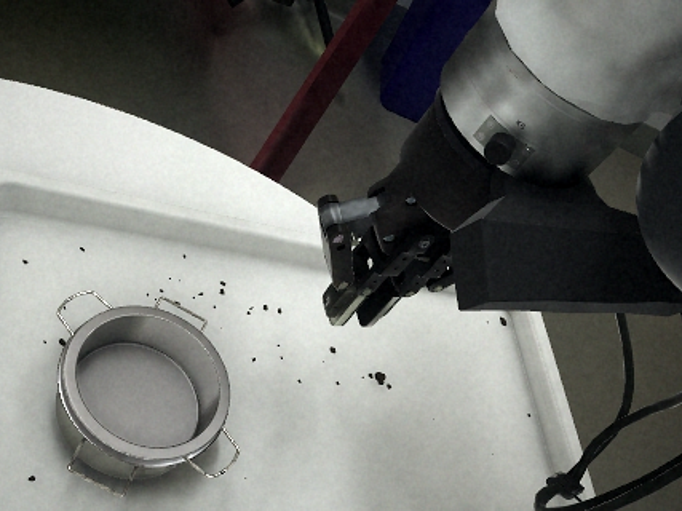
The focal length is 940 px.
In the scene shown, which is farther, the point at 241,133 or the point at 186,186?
the point at 241,133

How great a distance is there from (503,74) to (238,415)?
0.296 metres

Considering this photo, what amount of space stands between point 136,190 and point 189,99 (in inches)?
47.18

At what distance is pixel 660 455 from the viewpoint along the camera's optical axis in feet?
6.157

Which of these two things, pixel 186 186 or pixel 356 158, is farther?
pixel 356 158

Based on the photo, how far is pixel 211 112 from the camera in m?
1.841

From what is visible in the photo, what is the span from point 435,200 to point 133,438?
22.6 cm

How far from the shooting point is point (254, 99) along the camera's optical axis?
192.6 cm

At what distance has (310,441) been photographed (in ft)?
2.004

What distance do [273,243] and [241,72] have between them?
4.422 feet

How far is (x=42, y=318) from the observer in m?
0.569

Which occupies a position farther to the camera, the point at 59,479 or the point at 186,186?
the point at 186,186

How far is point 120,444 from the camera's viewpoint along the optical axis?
498 millimetres

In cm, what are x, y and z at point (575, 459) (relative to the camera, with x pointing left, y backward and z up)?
(-17.0, -68.1, -14.7)

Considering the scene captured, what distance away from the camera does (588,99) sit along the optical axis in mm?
392

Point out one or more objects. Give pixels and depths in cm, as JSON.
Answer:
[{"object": "metal pot", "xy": [118, 372], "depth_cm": 55.8}, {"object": "round metal container", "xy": [111, 459], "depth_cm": 51.5}]

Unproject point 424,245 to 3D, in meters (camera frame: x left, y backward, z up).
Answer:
(-0.044, -0.497, 0.006)

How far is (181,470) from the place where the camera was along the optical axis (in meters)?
0.555
